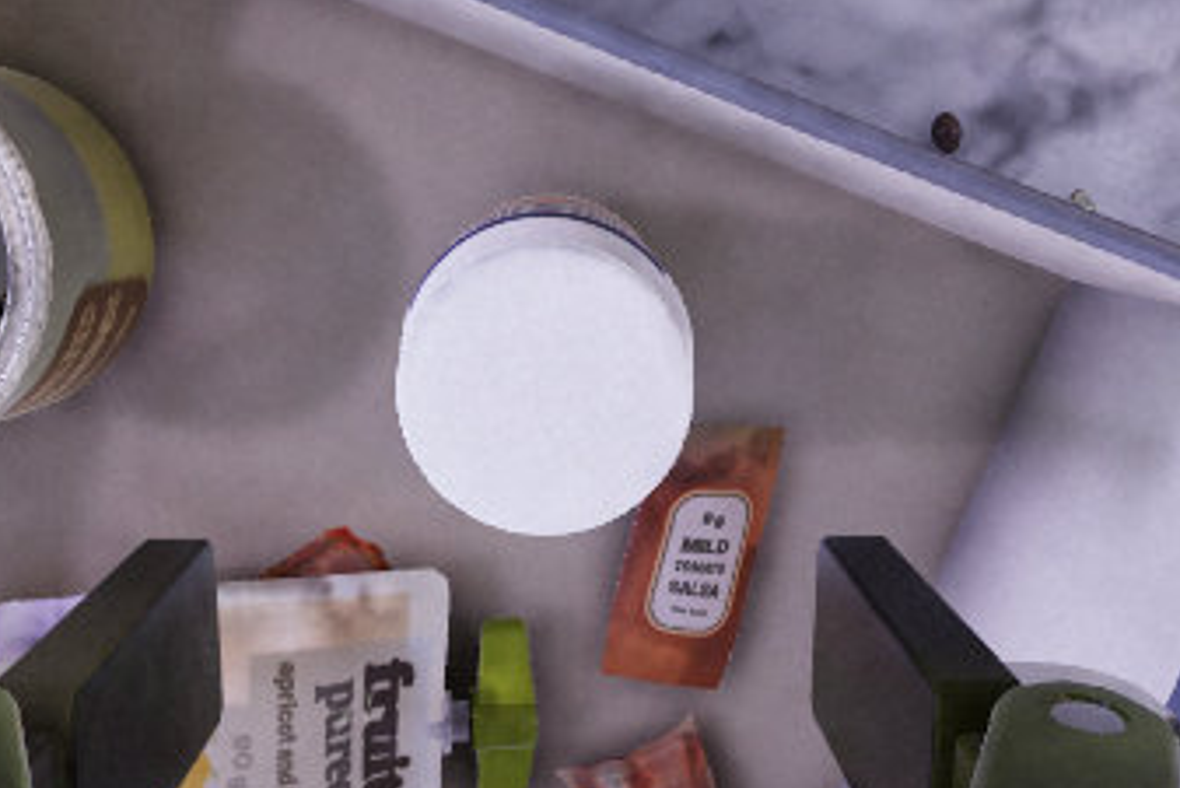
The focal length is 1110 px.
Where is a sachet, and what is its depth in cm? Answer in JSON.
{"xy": [681, 635], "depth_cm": 27.1}
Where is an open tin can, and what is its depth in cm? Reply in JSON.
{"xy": [8, 334], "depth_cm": 21.1}
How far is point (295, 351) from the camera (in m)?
0.270
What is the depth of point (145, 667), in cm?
10.0
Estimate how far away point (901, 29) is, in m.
0.256
